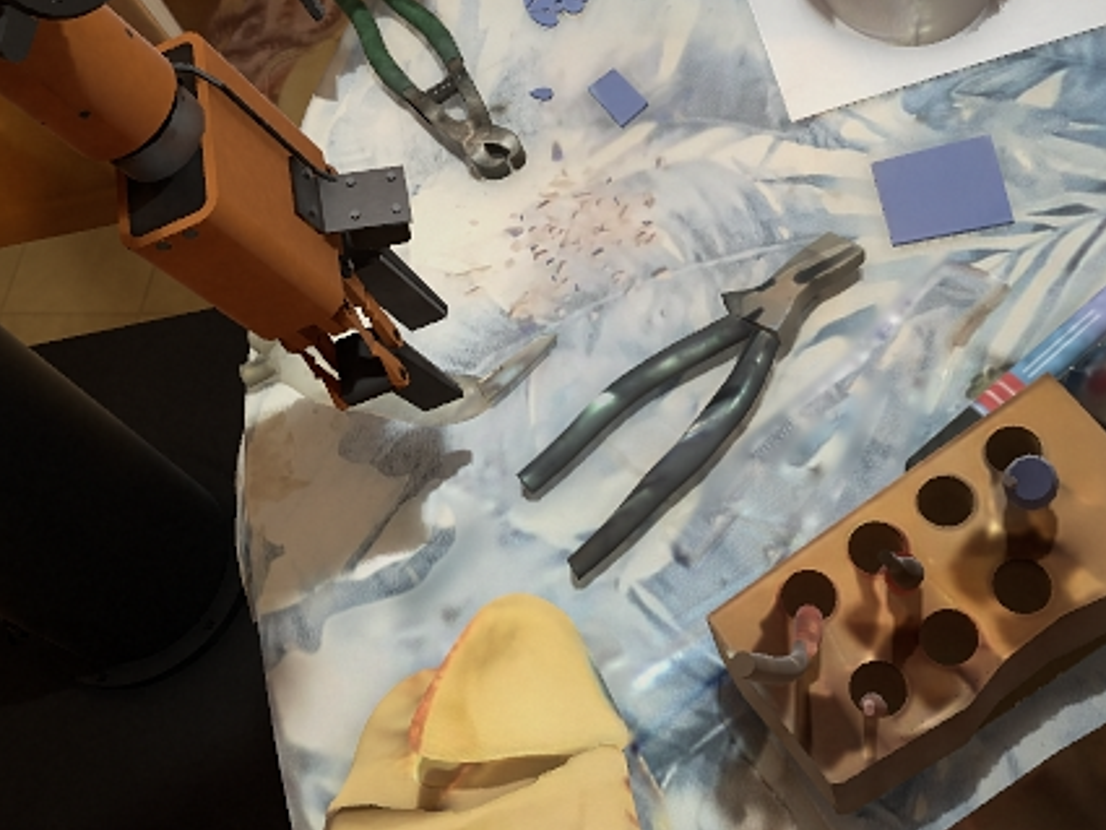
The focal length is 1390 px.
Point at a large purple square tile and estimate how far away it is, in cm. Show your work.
Position in the image: (930, 193)
Edge pixels: (882, 208), (1001, 178)
Span in the image = sqrt((1001 - 882)^2 + (208 - 178)^2) = 123 px
Physical span: about 6.2 cm
Distance = focal length * physical span / span in the image = 1390 * 6.2 / 123 = 70.1 cm
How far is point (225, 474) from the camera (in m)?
1.12
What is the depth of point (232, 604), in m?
1.06
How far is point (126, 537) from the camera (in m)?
0.95
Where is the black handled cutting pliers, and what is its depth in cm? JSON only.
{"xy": [810, 274], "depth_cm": 68.5}
